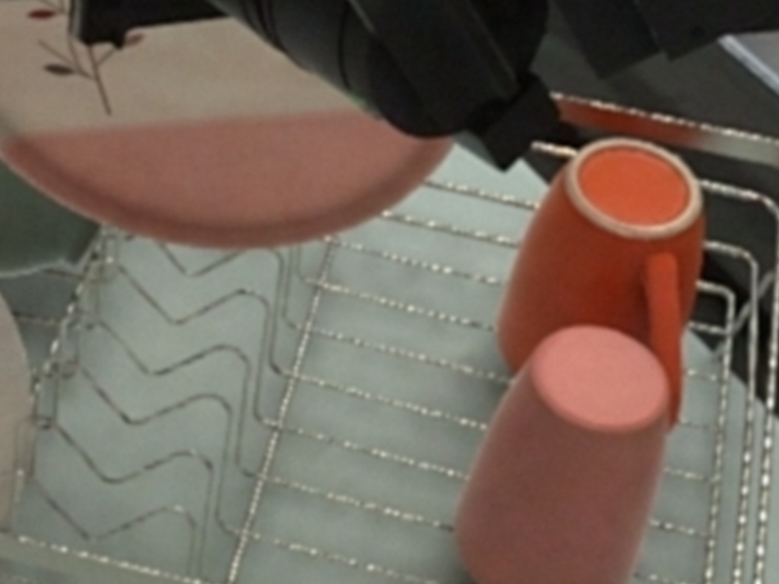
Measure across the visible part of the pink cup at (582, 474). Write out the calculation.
Actual size ≈ 7.1 cm
Endpoints: (482, 441), (655, 499)
Apparent size = sqrt((655 - 482)^2 + (499 - 441)^2) = 182 px
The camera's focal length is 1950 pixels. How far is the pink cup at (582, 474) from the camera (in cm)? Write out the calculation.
Distance from the camera = focal length * actual size / apparent size = 1950 * 7.1 / 182 = 76.1 cm
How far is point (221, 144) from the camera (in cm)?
75.8
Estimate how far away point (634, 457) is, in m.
0.741
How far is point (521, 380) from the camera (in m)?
0.757
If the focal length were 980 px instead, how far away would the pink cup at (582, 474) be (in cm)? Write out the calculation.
Distance from the camera = focal length * actual size / apparent size = 980 * 7.1 / 182 = 38.2 cm
